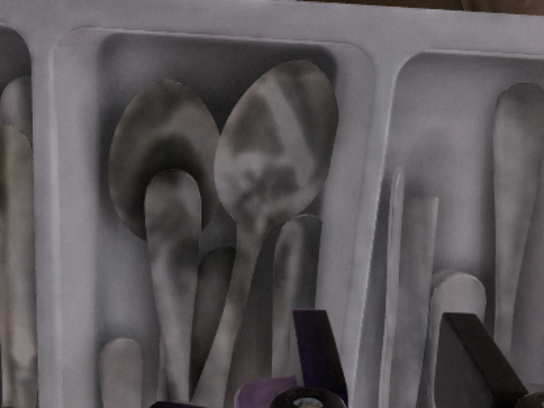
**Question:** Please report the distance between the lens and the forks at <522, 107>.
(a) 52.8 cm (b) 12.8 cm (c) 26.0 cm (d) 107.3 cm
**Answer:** c

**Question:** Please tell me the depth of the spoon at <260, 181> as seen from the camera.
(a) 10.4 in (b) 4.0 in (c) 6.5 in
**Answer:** a

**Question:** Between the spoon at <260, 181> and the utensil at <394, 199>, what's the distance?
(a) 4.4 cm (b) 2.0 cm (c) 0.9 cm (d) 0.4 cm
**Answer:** a

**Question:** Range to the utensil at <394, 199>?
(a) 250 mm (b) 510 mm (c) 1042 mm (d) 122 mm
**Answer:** a

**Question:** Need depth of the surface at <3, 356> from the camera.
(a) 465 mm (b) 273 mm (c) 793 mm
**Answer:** b

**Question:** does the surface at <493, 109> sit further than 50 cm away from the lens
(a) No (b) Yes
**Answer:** a

